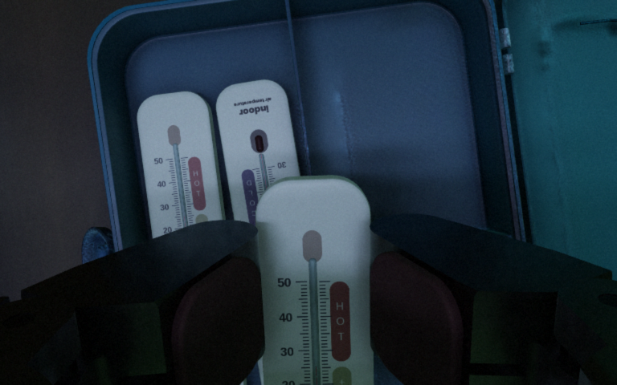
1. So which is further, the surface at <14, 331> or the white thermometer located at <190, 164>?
The white thermometer located at <190, 164>
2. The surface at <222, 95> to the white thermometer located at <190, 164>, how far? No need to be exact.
About 0.03 m
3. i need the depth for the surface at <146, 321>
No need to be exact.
About 0.10 m
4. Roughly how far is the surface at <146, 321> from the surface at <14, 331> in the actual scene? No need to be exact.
About 0.02 m
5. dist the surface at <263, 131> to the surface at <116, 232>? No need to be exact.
About 0.07 m
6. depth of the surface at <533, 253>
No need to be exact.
About 0.11 m
